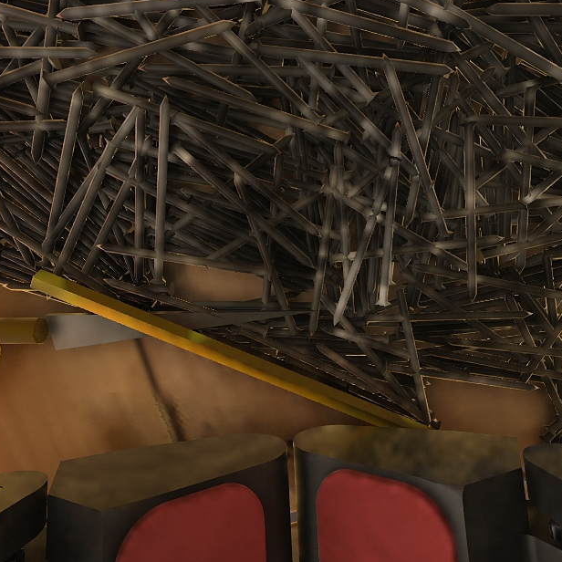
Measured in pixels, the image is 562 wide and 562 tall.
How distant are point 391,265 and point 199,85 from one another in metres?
0.071

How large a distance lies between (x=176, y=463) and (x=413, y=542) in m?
0.053

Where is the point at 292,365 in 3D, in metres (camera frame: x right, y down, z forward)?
(0.004, 0.026, 0.107)

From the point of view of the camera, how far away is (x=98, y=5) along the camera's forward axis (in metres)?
0.083

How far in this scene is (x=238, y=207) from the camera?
0.095m

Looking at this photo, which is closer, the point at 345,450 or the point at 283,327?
the point at 345,450

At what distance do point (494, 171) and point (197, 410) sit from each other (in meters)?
0.116

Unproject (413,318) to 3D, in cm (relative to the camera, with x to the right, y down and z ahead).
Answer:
(4.0, 1.1, 10.2)

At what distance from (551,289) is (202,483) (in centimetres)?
10.8

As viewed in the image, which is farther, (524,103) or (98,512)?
(524,103)

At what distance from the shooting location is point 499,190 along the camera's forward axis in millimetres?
96

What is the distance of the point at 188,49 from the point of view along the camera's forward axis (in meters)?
0.087

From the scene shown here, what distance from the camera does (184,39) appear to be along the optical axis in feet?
0.277

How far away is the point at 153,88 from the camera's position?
0.292 ft

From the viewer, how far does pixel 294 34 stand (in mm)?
86

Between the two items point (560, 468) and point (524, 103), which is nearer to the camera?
point (560, 468)

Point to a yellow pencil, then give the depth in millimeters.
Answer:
[389, 420], 103 millimeters

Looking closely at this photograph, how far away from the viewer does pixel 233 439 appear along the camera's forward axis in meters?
0.098
